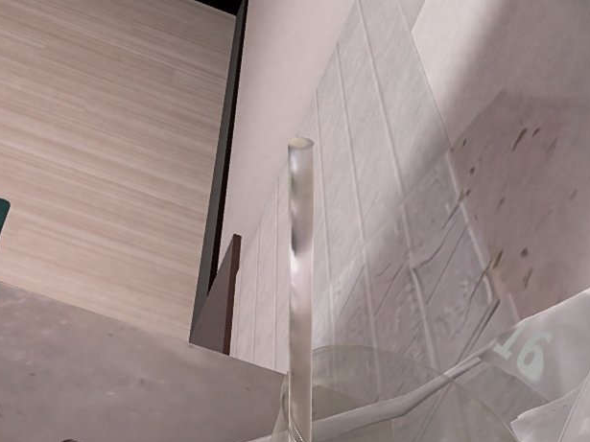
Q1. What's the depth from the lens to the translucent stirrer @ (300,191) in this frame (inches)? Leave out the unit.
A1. 12.8

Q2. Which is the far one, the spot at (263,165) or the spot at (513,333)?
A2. spot at (263,165)

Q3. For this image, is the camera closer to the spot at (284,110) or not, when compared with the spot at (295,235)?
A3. Nope.

